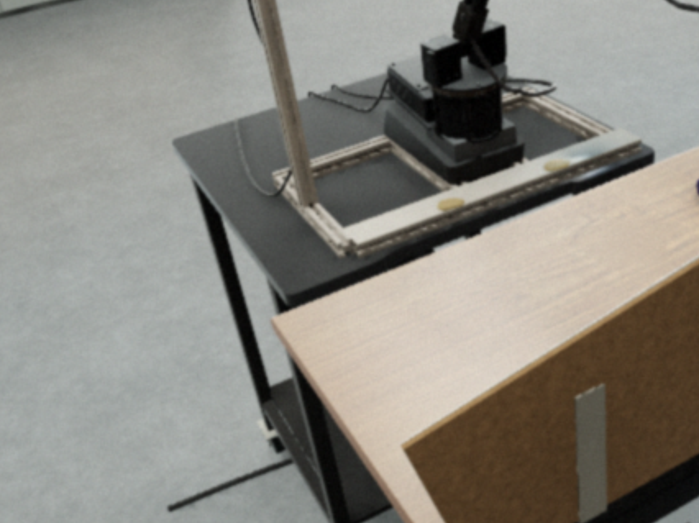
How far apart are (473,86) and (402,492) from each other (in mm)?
530

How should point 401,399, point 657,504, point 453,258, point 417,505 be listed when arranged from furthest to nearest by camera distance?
point 453,258
point 657,504
point 401,399
point 417,505

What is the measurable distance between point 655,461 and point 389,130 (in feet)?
2.20

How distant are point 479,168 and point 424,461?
600 millimetres

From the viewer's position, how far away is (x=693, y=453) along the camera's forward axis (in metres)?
0.65

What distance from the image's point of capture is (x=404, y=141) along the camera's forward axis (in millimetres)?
1154

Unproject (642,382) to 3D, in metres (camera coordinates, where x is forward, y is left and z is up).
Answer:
(0.581, -0.199, -0.083)

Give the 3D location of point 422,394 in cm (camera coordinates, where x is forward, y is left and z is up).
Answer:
(73.3, -6.1, -11.1)

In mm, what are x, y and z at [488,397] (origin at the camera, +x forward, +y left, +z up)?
(522, -83, -82)

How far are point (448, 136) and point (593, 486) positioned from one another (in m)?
0.55

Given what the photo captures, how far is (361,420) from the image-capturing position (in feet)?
2.36

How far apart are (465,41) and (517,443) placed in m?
0.58

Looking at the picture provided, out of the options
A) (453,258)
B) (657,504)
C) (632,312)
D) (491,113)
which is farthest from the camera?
(491,113)

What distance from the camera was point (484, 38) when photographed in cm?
101.5

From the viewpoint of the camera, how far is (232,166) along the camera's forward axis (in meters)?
1.25

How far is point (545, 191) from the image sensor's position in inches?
41.51

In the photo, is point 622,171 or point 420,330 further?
point 622,171

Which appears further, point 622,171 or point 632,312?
point 622,171

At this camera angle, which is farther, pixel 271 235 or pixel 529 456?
pixel 271 235

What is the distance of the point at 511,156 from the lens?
107.5 centimetres

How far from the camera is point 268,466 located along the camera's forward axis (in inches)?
65.85

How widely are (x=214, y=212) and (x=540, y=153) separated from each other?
1.775 feet

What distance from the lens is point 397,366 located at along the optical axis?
2.519 ft
